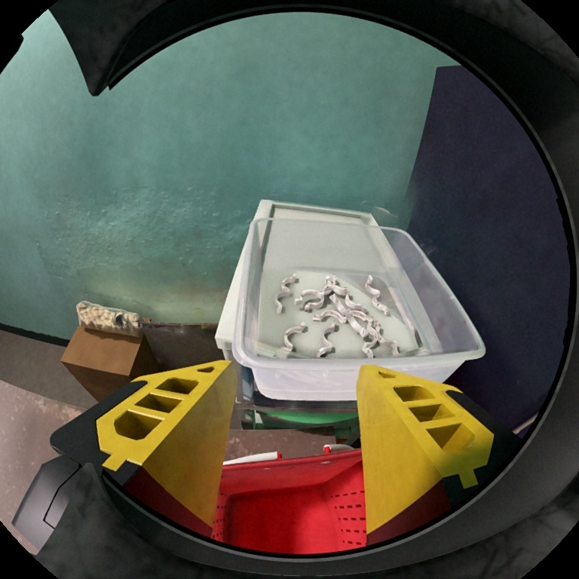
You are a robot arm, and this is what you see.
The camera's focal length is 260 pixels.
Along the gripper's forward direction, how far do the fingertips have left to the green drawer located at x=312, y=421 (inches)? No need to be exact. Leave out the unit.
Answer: 7
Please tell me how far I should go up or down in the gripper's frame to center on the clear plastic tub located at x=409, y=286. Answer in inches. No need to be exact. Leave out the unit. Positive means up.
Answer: -3
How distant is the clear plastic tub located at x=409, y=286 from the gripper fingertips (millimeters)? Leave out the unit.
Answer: 284
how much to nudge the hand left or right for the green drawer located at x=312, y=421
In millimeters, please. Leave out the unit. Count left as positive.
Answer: -25
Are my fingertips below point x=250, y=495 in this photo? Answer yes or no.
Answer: no
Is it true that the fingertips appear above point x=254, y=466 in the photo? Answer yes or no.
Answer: yes
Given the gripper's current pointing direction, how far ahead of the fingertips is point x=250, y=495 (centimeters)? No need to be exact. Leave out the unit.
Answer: 5
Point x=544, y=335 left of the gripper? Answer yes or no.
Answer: no
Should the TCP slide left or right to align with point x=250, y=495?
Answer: left
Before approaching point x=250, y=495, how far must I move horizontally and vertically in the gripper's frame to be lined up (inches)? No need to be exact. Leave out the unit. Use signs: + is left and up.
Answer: 3, -14
